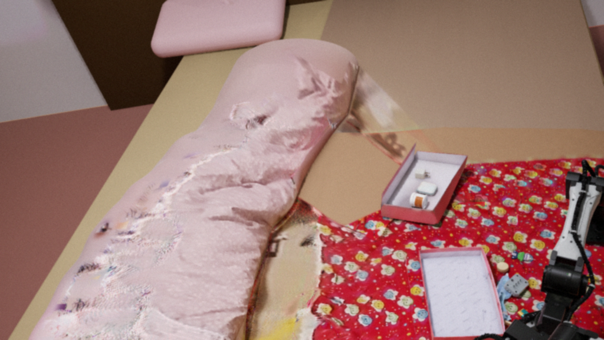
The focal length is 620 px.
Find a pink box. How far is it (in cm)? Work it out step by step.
Location: (391, 202)
Endpoints: (395, 172), (451, 197)
Apparent size = sqrt((451 - 395)^2 + (197 - 172)^2) = 61 px
Physical size ≈ 18.3 cm
Depth = focal length * physical size / apparent size = 620 * 18.3 / 61 = 186.0 cm
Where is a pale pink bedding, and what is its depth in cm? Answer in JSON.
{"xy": [187, 257], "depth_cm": 173.1}
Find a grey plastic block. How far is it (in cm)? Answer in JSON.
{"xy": [511, 284], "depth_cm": 161.3}
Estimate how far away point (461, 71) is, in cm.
249.3
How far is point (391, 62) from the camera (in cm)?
263.9
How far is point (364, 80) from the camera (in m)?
2.573
